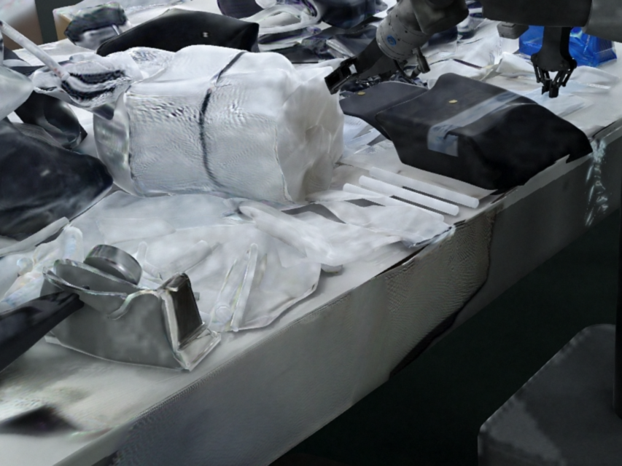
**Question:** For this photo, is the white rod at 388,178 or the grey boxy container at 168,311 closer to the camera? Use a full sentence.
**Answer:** Looking at the white rod at 388,178 and the grey boxy container at 168,311, the camera sits closer to the grey boxy container.

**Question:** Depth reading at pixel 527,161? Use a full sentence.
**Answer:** Seen from the camera, pixel 527,161 lies at a depth of 1.72 metres.

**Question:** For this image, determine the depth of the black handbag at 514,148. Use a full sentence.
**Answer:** The estimated depth of the black handbag at 514,148 from the camera is 1.71 metres.

